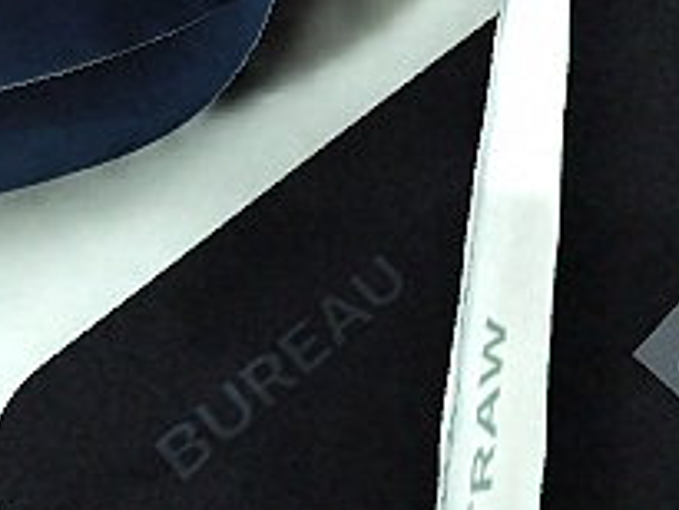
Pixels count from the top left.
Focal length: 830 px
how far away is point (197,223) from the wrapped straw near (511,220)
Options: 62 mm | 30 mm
62 mm
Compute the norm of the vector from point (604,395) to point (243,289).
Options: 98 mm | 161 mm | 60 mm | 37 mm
60 mm
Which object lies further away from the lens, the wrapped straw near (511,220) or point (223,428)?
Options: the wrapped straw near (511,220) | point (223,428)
point (223,428)
